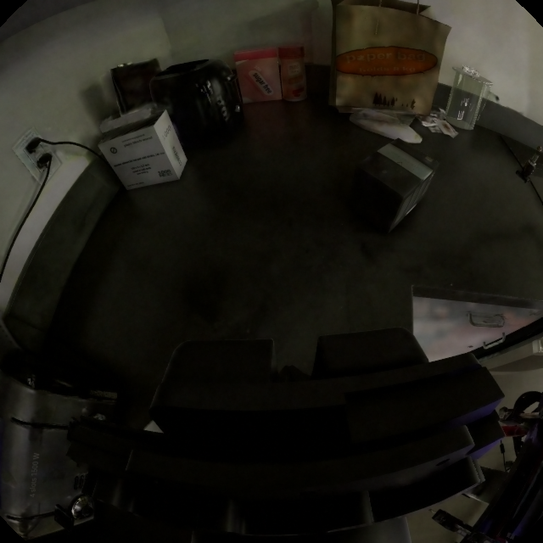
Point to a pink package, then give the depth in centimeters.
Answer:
[256,66], 53.3 centimeters

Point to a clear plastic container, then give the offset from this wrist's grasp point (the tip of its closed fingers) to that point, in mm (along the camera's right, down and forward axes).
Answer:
(458, 106), offset (512, -524, 307)

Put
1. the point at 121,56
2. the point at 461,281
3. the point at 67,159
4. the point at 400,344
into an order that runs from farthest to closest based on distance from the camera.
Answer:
the point at 121,56 → the point at 67,159 → the point at 461,281 → the point at 400,344

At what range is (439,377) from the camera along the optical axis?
0.107 feet

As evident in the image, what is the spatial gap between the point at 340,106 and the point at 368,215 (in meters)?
0.325

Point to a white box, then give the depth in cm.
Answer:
(152, 133), 37.9 cm

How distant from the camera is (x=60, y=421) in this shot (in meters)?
0.172

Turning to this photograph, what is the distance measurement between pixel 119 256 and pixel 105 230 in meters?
0.101

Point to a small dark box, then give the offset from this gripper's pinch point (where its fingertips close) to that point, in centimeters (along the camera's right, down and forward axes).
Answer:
[378,174], offset (13.7, -19.7, 15.8)

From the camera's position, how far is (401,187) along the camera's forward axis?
0.964 feet

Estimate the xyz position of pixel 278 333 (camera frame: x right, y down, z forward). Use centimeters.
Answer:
(0.9, 7.9, 31.1)

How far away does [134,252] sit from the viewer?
0.406m

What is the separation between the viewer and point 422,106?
1.446 ft

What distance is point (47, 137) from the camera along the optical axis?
295 millimetres

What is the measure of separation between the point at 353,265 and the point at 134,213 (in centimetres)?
43.0

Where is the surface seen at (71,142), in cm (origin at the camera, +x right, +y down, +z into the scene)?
(-37.2, -23.9, 32.0)

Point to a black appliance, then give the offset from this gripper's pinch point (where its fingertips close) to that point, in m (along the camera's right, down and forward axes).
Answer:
[180,87], offset (-0.199, -0.440, 0.247)

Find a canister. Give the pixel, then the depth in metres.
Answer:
(293,61), 0.501 metres

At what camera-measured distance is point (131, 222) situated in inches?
17.54

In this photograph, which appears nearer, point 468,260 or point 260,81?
point 468,260

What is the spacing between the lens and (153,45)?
0.466 m

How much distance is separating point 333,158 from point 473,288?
0.355m

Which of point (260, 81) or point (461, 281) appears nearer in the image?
point (461, 281)
